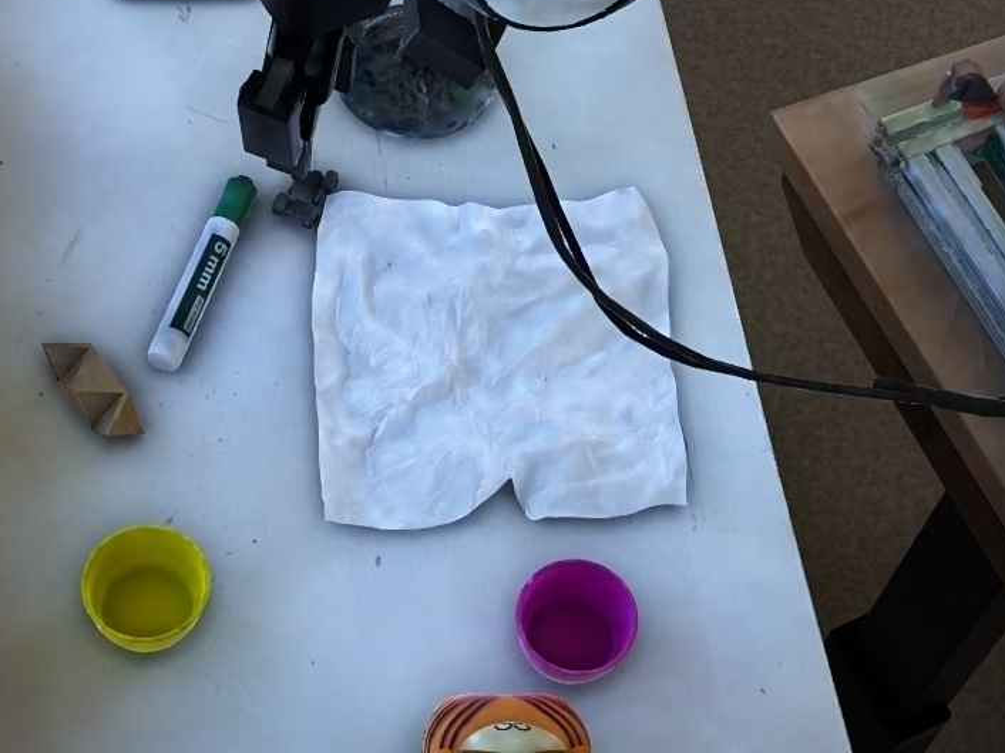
The yellow small bowl at (154, 580) less wide than 13 centimetres? (Y/N)
Answer: Y.
Camera distance of the angular wooden block (cm)?
Answer: 116.2 centimetres.
the magenta small bowl at (588, 618), width
[cm]
Answer: 6.0 centimetres.
Can you measure the white paper towel at (531, 389) to the marker at (184, 313) (cm)?
Answer: 18.6 centimetres.
